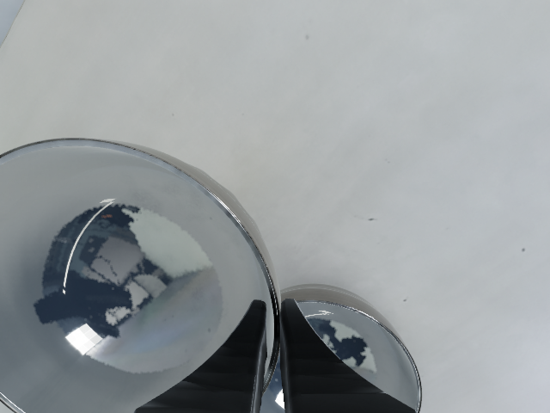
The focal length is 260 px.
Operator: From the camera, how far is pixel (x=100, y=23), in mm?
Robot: roughly 236 mm
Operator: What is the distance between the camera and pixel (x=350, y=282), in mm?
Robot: roughly 244 mm
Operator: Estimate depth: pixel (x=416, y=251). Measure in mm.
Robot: roughly 229 mm
